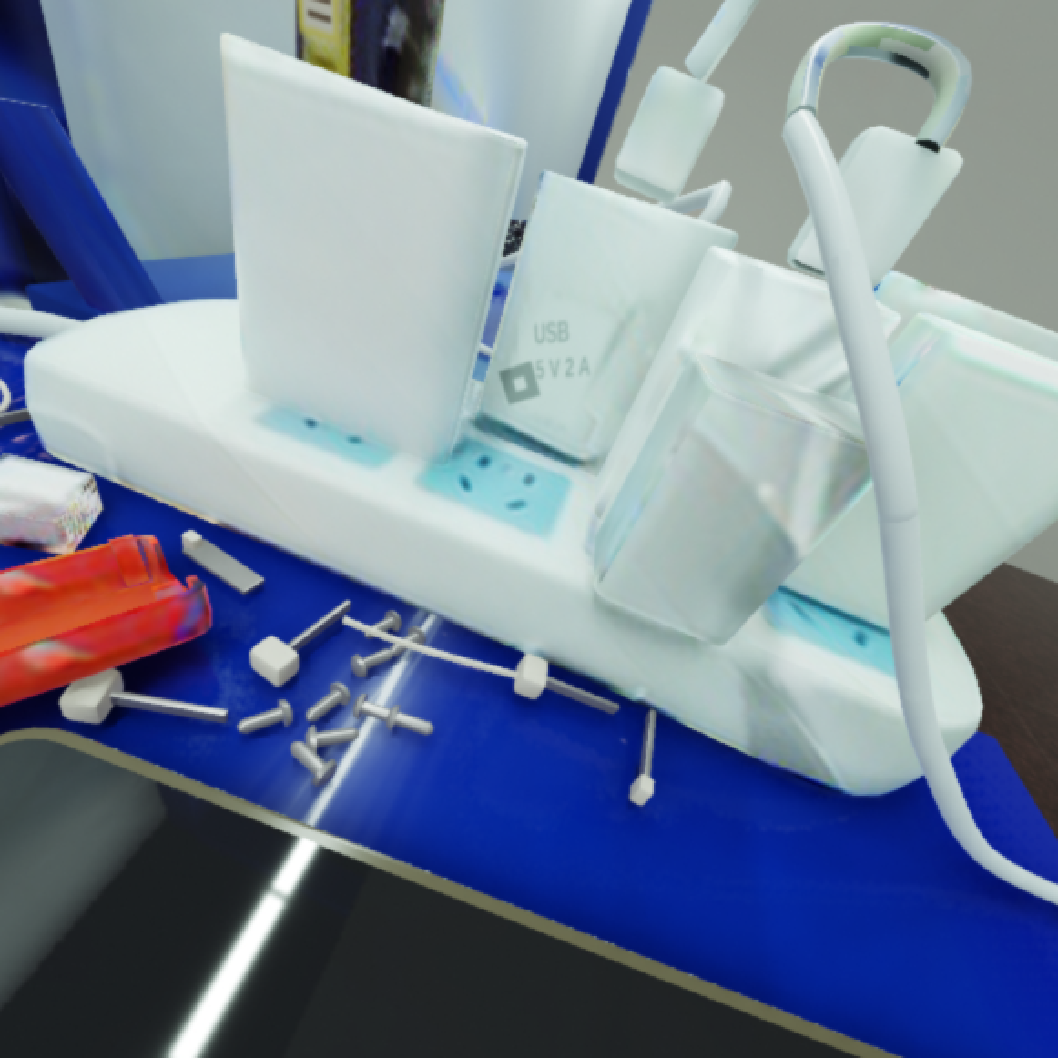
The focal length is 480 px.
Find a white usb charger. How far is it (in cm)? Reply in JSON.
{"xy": [427, 206], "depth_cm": 8.7}
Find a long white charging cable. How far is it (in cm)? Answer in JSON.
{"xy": [905, 587], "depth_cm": 6.2}
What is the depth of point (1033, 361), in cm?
8.0
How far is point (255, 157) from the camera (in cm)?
9.1
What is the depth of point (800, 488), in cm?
7.3
